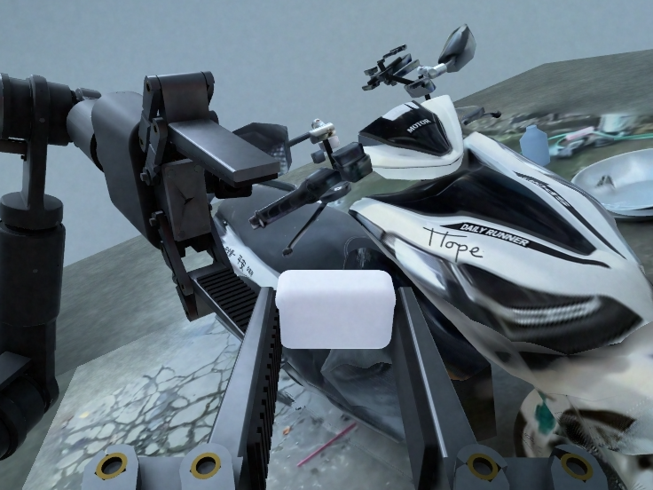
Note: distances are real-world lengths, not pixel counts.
The segment joining the point at (423, 440) and the point at (46, 207) has a length of 0.44 m.
The point at (395, 425) lies at a distance from the point at (128, 474) of about 1.07 m.
Between the point at (247, 309) and the point at (128, 474), the one lying at greater depth is the point at (247, 309).
Measured from the camera, the point at (46, 207) is 0.43 m away.
Checking the point at (158, 234) against the point at (395, 425), the farther from the camera turns out to be the point at (395, 425).
As far as I can tell, the point at (276, 260) is 1.17 m from the camera.
The distance between the lens and the point at (423, 440) is 0.10 m.
